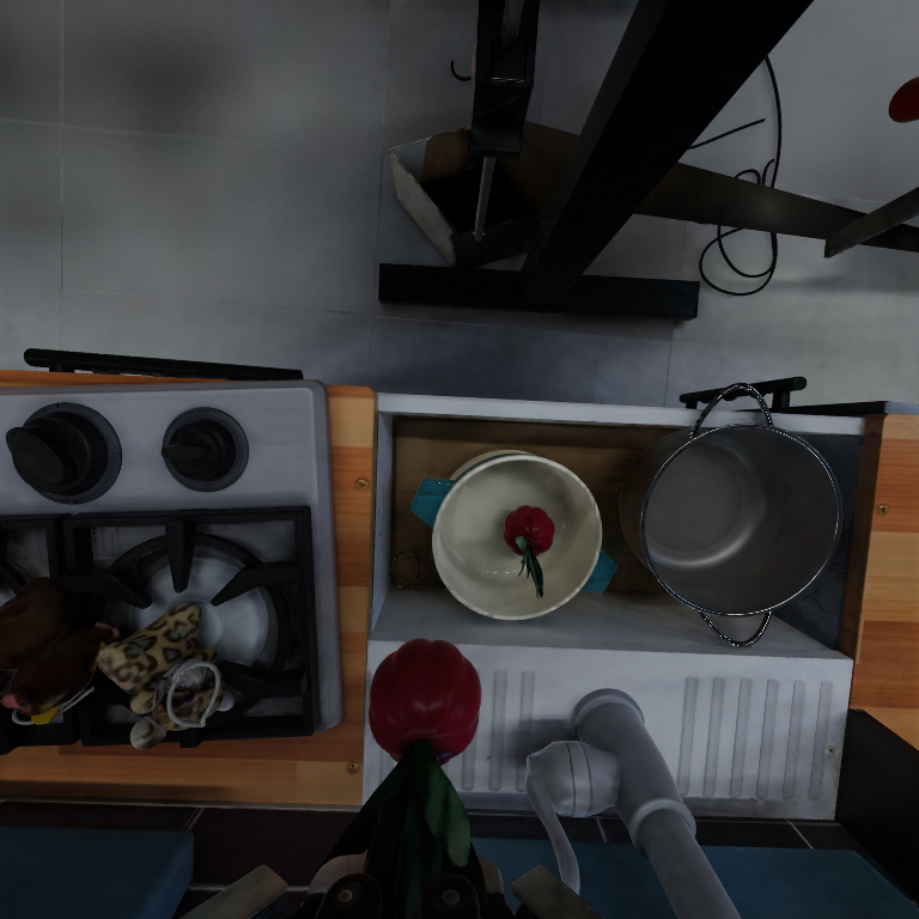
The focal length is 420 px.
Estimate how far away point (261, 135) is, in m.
0.788
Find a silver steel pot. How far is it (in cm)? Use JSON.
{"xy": [736, 523], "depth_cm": 33.4}
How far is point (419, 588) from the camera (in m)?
0.368
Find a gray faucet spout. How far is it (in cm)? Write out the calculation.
Pixel: (661, 843)
Opposite edges: (661, 885), (707, 859)
Apparent size = √((707 − 661)² + (885 − 859)²) = 53 px
Real size ≈ 2.3 cm
Depth = focal length × real size ÷ apparent size = 420 × 2.3 ÷ 53 = 18.2 cm
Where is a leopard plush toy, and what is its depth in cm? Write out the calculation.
Pixel: (156, 659)
Opposite edges: (145, 627), (188, 728)
Apparent size = √((188 − 145)² + (728 − 627)²) = 110 px
Real size ≈ 5.9 cm
Depth = focal length × real size ÷ apparent size = 420 × 5.9 ÷ 110 = 22.5 cm
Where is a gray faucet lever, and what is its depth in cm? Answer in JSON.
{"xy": [571, 771], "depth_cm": 22.0}
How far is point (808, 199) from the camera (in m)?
0.357
